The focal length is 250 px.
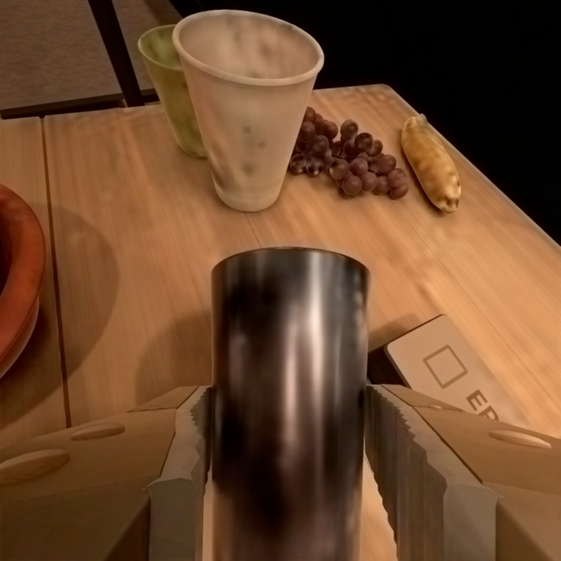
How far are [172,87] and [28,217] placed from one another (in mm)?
138

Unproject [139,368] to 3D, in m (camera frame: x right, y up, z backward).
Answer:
(-0.089, -0.055, -0.158)

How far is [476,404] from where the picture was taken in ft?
0.450

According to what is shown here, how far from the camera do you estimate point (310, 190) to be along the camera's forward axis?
25.3cm

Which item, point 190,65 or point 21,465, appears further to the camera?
point 190,65

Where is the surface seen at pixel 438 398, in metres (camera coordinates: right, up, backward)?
(0.085, -0.063, -0.136)

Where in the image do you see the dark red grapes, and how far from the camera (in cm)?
(318,153), 24.7 cm

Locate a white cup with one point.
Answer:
[222,59]

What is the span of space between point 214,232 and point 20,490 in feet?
0.665

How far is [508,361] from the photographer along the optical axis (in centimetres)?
19.4

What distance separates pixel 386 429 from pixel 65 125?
0.362 m

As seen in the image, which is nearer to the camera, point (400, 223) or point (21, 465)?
point (21, 465)

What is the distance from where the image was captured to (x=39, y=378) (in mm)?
149

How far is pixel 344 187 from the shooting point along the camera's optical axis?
23.6 centimetres

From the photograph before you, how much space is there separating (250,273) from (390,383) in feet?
0.381

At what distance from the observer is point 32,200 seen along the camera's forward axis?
205 millimetres

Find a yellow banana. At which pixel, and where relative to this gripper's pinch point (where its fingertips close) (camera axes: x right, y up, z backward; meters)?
(441, 184), offset (0.154, 0.152, -0.139)

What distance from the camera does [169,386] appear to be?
156 mm

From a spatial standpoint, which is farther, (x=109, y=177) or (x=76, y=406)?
(x=109, y=177)

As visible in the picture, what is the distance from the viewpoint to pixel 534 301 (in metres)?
0.224
